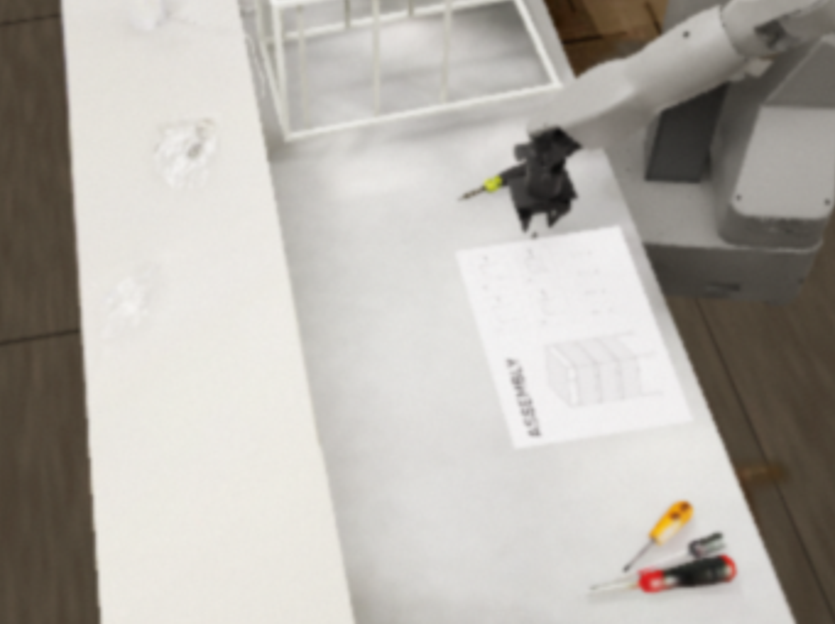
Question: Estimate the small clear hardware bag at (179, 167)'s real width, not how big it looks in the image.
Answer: 0.3 ft

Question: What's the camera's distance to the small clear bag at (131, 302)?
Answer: 5.8 ft

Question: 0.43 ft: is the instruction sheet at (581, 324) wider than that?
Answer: yes

